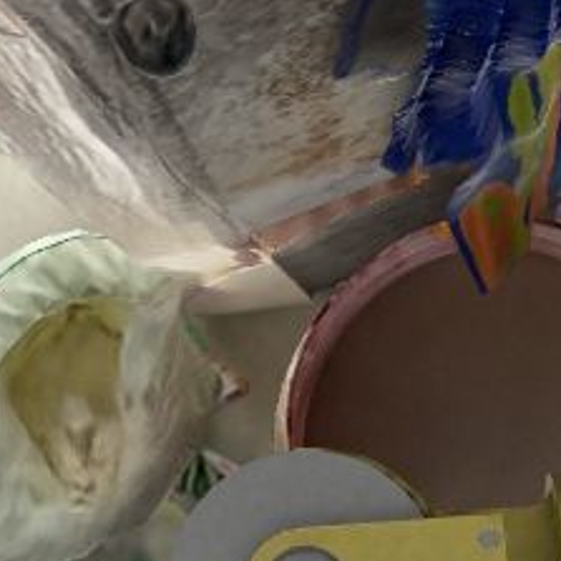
How far is the crumpled blue printed sheet at (544, 33) from where the picture was taken in meters? No need to be exact. Just the number.
Answer: 0.9
what depth is the open whitish-green sack at (31, 436) at
[meters] No need to be exact. Just the number.
Answer: 1.6
What's farther from the viewpoint: the surface at (162, 542) or the surface at (300, 514)?
Answer: surface at (162, 542)
What is the depth value of the surface at (172, 325) in meters? No need to be exact. Just the number.
Answer: 1.7
What distance separates the surface at (66, 320) from the camera in meters? No need to be exact. Just the number.
Answer: 1.7
Kindly provide the distance between the crumpled blue printed sheet at (544, 33) and the open whitish-green sack at (31, 436). [meters] No need to be exact. Just the number.
Answer: 0.8
